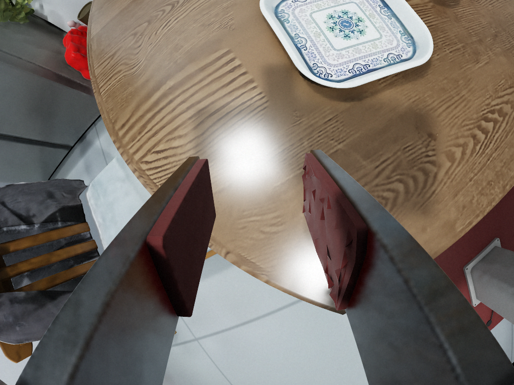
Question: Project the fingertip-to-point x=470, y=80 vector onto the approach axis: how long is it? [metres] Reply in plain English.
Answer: Only counting the approach direction, point x=470, y=80 is forward of the fingertip plane by 0.12m.

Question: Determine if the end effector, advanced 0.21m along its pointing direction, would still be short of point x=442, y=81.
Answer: No.

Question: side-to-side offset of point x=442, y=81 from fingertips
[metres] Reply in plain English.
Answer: Relative to the jaws, the side-to-side position of point x=442, y=81 is 0.19m right.

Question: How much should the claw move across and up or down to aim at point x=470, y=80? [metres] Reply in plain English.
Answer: To center point x=470, y=80 on the tool axis, the gripper moves 0.23m right and 0.07m up.

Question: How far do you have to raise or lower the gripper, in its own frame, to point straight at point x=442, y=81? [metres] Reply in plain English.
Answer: In the tool frame, the up-or-down offset from the tool line to point x=442, y=81 is 0.06m up.

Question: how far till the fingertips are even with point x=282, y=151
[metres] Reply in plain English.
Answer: The along-axis distance from the fingertips to point x=282, y=151 works out to 0.13m.

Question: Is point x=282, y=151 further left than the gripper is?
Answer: No.

